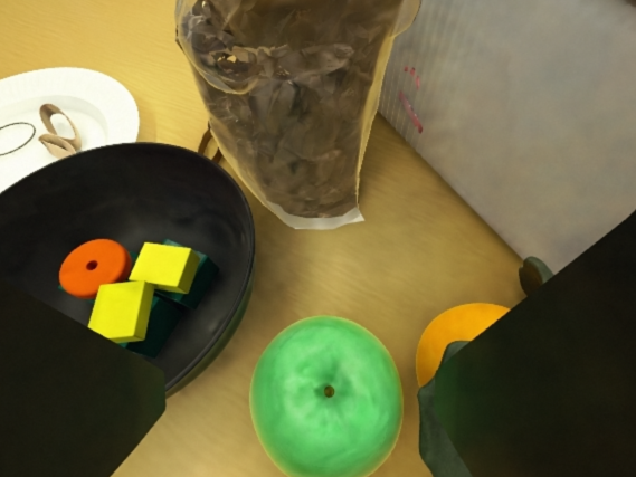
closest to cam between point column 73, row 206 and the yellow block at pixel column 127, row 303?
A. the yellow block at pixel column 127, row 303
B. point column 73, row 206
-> A.
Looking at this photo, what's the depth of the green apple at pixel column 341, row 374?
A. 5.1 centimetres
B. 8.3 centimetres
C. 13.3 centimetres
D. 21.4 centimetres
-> C.
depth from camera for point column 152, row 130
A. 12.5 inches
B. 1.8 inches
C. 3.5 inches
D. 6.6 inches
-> A.
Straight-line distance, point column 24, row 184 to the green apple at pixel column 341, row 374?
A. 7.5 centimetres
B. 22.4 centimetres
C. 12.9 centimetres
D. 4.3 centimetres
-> B.
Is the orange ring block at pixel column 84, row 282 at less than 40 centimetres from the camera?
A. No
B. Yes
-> B.
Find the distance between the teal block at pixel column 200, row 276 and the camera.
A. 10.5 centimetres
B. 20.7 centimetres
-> B.
